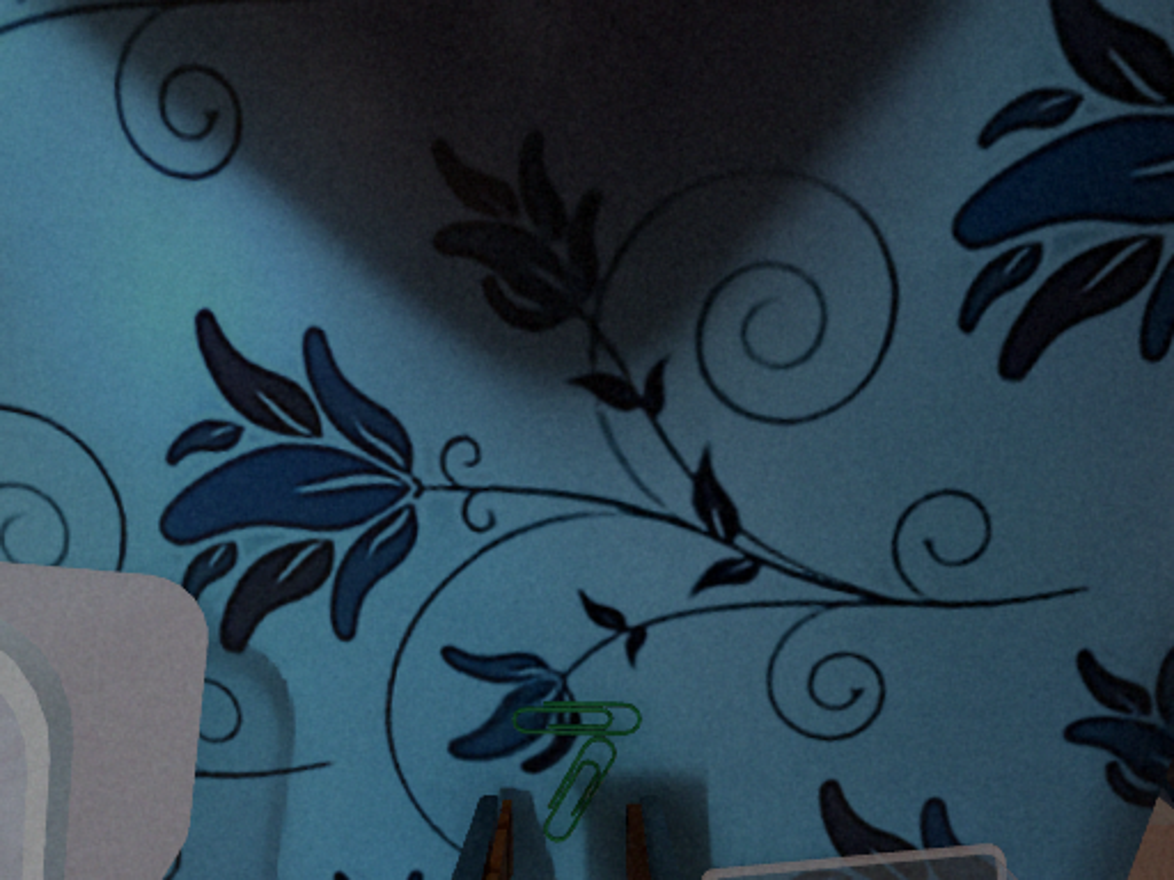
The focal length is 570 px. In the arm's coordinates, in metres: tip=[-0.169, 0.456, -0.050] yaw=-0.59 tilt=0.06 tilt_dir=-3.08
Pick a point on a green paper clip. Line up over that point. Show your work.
Green paper clip: at (535, 709)
Spot straight below the gripper: (573, 790)
Error right in the picture ≈ -0.009 m
Error up in the picture ≈ 0.022 m
Picture right, in the arm's axes = (cos(yaw), sin(yaw)) = (cos(-0.59), sin(-0.59)) = (0.831, -0.556)
Picture up, in the arm's axes = (-sin(yaw), cos(yaw)) = (0.556, 0.831)
Move = error right × picture right + error up × picture up = -0.009 × (0.831, -0.556) + 0.022 × (0.556, 0.831) = (0.005, 0.023) m
New position = tip + move = (-0.169, 0.456) + (0.005, 0.023) = (-0.164, 0.479) m
Distance to move = √(0.005² + 0.023²) = 0.024 m
Lined up already (within 0.02 m)? 0.024 ≥ 0.02, so no
